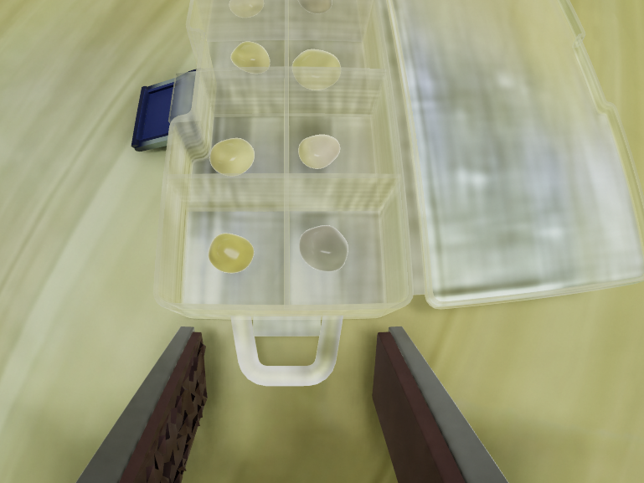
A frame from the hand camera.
Query: Could you estimate how far the small pale gemstone @ x=322, y=154 is from the camera?
Result: 13.2 cm
Query: I need to know: is the small grayish gemstone @ x=329, y=257 over 20 cm from the camera?
Result: no
Query: Checking: how far is the small yellow gemstone @ x=234, y=257 from the small pale gemstone @ x=322, y=154?
Result: 4.2 cm
Query: Estimate depth: the pale yellow gemstone @ x=225, y=156.
Result: 12.9 cm
Query: Any idea how far the pale yellow gemstone @ x=225, y=156 is from the small grayish gemstone @ x=329, y=257?
Result: 4.4 cm
Query: How far does pixel x=120, y=275 lie from the point of view of this shot?
Result: 12.6 cm
